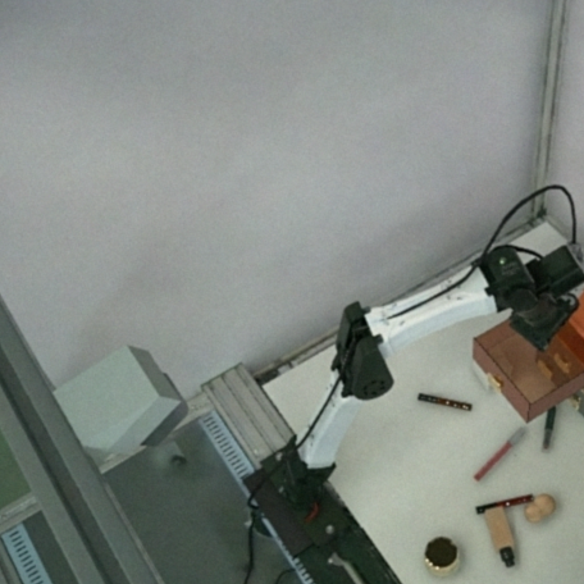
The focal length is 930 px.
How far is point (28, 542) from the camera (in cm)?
163.1
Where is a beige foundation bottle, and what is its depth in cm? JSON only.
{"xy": [498, 542], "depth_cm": 157.4}
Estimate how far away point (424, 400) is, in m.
1.761
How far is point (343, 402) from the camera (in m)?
1.417
